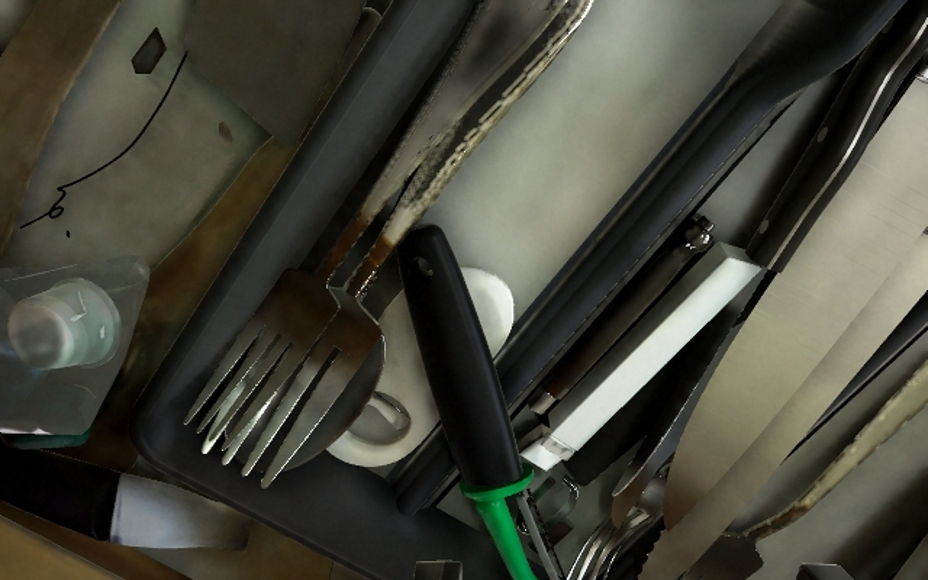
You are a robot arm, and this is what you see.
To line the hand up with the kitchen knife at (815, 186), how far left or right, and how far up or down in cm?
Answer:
9.3 centimetres to the right and 7.6 centimetres up should do it.
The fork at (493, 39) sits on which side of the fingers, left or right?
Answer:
I'd say left.
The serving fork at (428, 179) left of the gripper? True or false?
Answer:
true
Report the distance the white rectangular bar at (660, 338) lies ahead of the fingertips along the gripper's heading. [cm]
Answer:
About 17.8 centimetres along the axis.
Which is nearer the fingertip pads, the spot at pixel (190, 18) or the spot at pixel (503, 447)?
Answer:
The answer is the spot at pixel (503, 447).
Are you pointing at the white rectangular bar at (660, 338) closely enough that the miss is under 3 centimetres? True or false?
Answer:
false
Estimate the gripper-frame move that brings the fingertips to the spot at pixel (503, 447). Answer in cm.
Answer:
In the end effector's own frame, reaching the spot at pixel (503, 447) takes a move of 1.2 centimetres to the left, 2.5 centimetres down and 18.4 centimetres forward.
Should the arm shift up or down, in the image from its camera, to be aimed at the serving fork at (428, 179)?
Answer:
The answer is up.
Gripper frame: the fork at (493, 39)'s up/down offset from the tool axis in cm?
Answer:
Should be 12.4 centimetres up.
